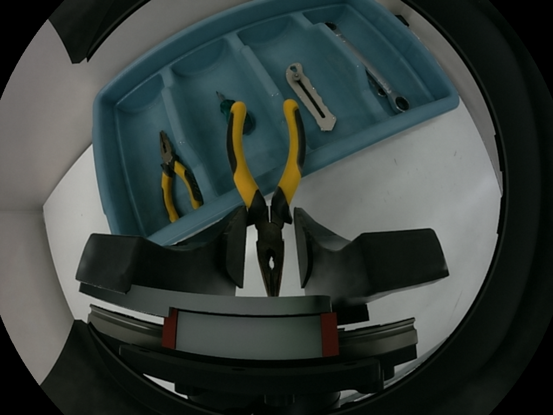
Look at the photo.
In this image, the depth of the yellow black pliers at (x=165, y=150) is roughly 28.5 cm.
The distance from the camera to the silver utility knife at (x=322, y=119) comes out to 27.4 cm.
The range from the camera to the spot at pixel (x=184, y=39) is 21.7 cm.
Seen from the camera, the spot at pixel (x=186, y=79) lies at a depth of 28.5 cm.
From where the picture was taken, the spot at pixel (x=149, y=226) is about 25.4 cm away.
